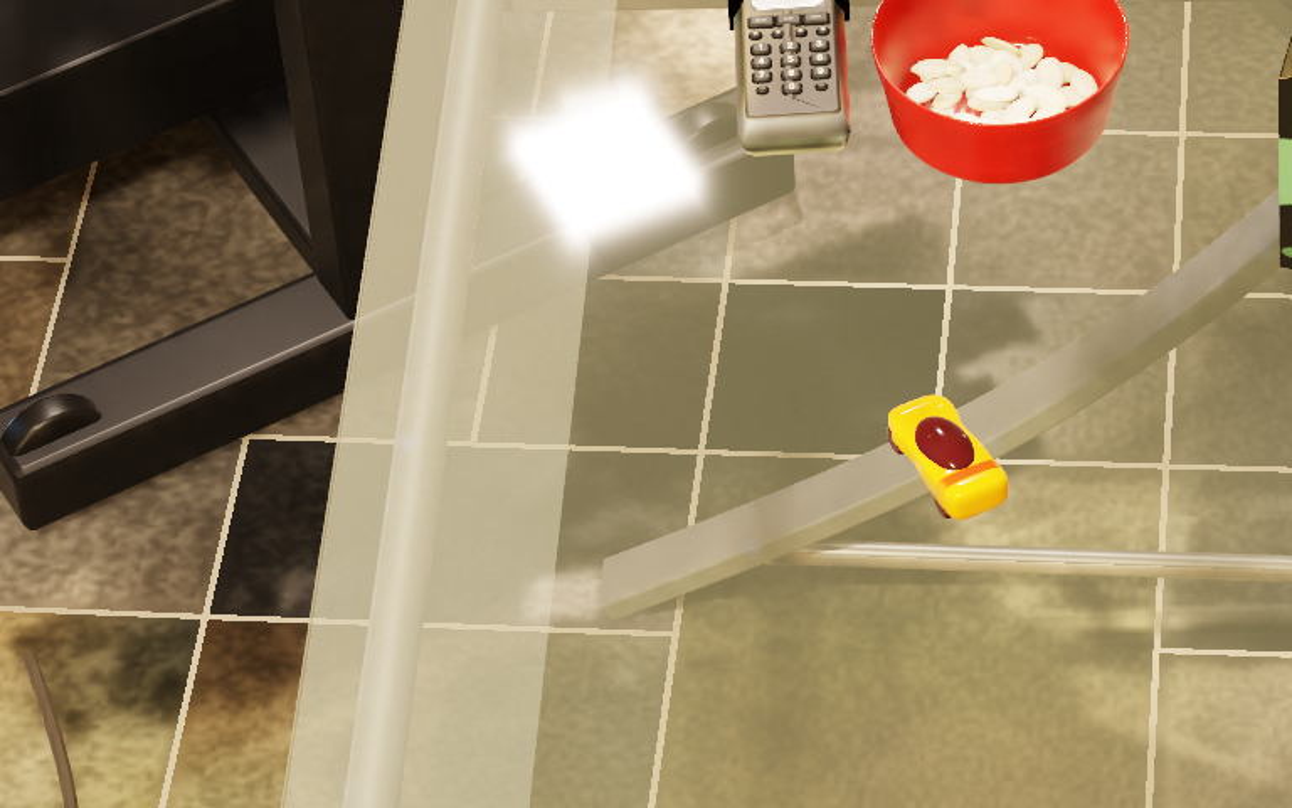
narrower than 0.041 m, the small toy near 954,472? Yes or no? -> Yes
